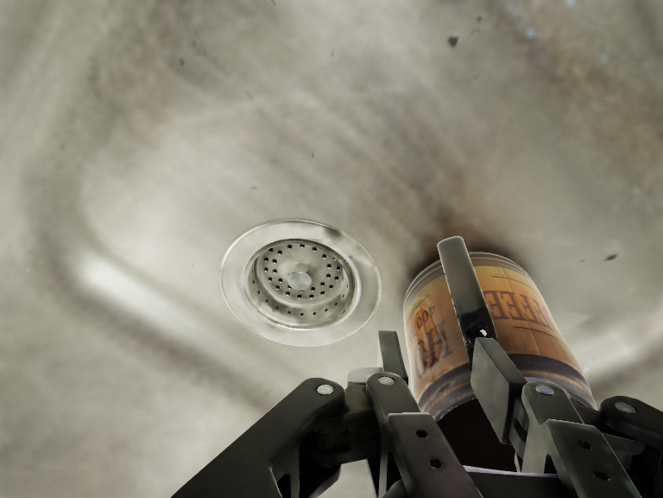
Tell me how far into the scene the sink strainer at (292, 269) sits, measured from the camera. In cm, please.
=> 32.3 centimetres.
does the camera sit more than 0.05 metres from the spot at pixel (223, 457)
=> Yes.
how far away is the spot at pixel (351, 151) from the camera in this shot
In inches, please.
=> 9.3 inches.
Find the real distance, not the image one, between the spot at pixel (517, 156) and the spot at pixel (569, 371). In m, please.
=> 0.117 metres.
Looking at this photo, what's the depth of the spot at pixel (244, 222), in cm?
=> 27.0 centimetres.
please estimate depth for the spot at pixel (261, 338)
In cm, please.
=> 33.1 centimetres.
